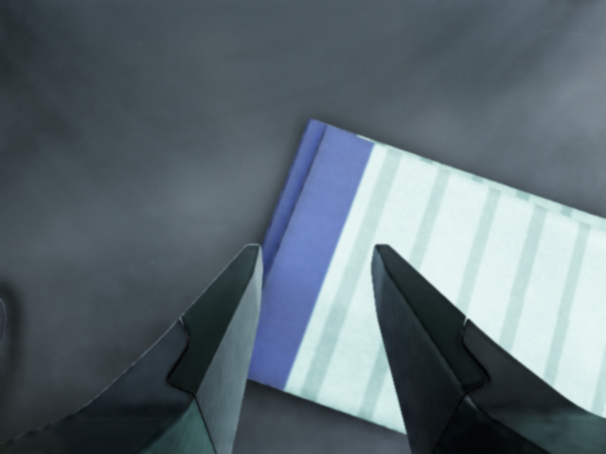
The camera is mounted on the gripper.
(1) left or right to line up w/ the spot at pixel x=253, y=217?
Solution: left
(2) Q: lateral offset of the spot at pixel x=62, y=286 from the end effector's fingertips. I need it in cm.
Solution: left: 10.4
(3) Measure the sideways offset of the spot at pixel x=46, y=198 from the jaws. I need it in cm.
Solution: left: 11.3
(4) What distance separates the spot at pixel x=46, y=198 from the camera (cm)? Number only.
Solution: 14.3
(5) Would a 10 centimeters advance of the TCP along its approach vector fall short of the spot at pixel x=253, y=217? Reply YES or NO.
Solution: NO
